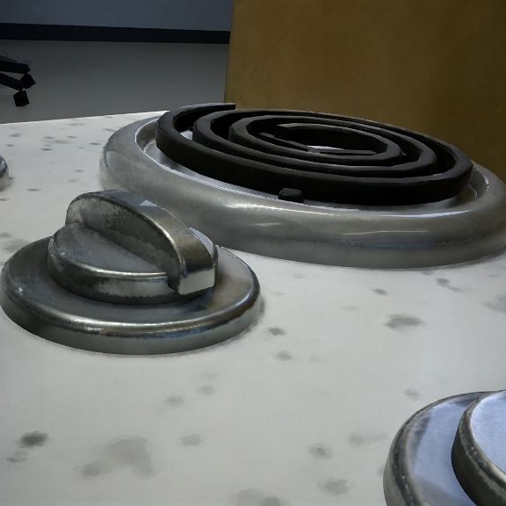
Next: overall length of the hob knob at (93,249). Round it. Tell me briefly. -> Estimated 4cm.
